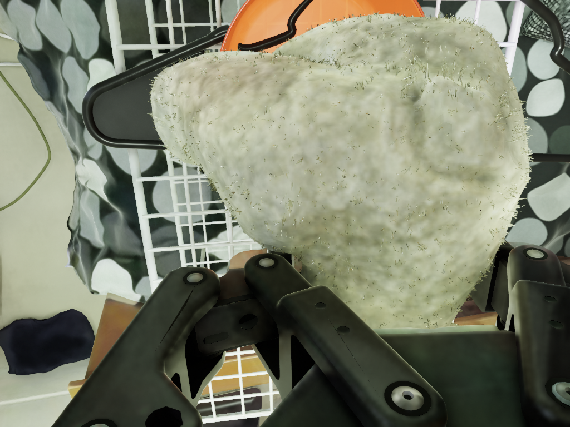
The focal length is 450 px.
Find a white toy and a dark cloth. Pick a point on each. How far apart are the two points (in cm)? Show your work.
White toy: at (298, 135), depth ≈ 10.2 cm
Dark cloth: at (54, 343), depth ≈ 164.9 cm
Gap in the image plane ≈ 98.7 cm
Depth gap = 164.9 − 10.2 = 154.7 cm
Distance = √(gap in the image plane² + depth gap²) = √(98.7² + 154.7²) = 183.5 cm
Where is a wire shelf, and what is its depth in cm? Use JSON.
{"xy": [142, 204], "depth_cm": 29.7}
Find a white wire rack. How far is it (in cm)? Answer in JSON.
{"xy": [151, 12], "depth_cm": 42.0}
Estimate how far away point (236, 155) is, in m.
0.11
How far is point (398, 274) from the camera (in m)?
0.12
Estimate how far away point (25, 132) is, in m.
1.34
